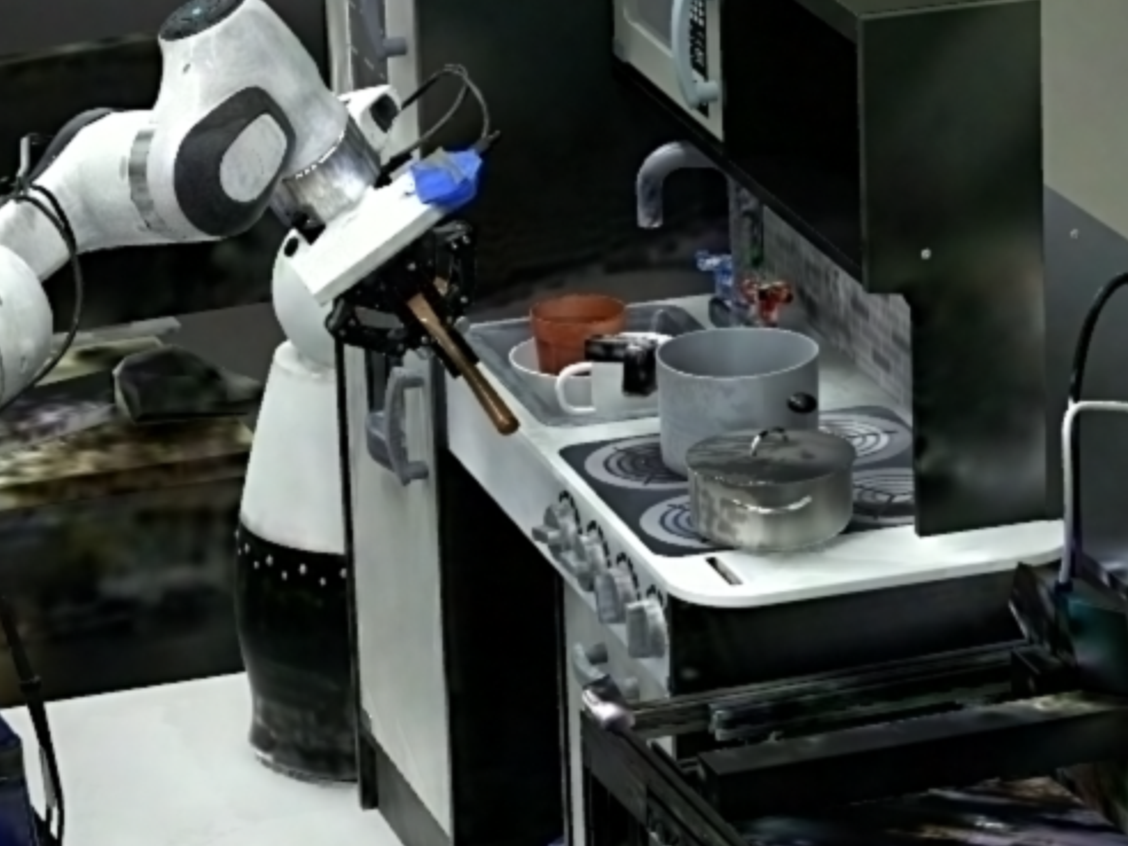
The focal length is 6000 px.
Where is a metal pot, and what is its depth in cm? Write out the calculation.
Location: (732, 510)
Edges: (690, 502), (852, 505)
Size in the image = sqrt((852 - 690)^2 + (505 - 502)^2) = 162 px
Real size: about 11.3 cm
Depth = focal length * real size / size in the image = 6000 * 11.3 / 162 = 418.5 cm
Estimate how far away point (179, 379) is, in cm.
612.5
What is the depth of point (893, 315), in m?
4.465
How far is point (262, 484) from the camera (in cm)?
513.5
